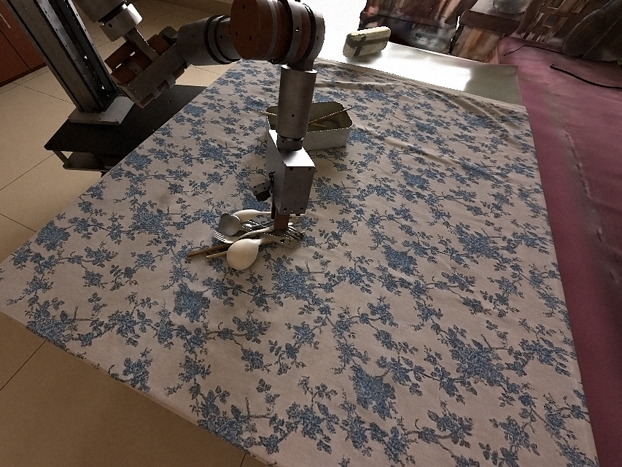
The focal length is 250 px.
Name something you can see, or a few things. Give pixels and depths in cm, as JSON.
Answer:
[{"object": "metal spoon", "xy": [229, 226], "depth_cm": 48.1}, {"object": "white spoon", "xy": [244, 248], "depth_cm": 44.9}, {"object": "rounded elongated block", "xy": [372, 41], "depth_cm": 97.6}]

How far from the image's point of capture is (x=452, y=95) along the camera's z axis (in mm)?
886

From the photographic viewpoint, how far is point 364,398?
375mm

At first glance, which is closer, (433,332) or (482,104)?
(433,332)

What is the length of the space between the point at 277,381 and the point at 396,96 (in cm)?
89.4

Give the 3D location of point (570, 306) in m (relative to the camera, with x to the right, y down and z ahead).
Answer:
(0.590, 0.168, 0.633)

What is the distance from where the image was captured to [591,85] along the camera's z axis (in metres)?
1.299

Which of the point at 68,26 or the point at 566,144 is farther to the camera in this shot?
the point at 566,144

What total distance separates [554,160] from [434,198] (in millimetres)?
652

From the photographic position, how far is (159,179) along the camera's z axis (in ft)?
1.789

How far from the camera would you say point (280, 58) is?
28.2cm

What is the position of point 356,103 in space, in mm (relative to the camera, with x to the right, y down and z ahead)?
(140, -417, 809)

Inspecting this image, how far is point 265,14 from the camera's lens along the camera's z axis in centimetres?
23.6

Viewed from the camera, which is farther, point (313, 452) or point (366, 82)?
point (366, 82)

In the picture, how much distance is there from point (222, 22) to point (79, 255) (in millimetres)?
466

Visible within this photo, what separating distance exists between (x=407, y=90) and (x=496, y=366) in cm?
84.0

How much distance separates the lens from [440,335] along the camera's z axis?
0.444 metres

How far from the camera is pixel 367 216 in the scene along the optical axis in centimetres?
56.3
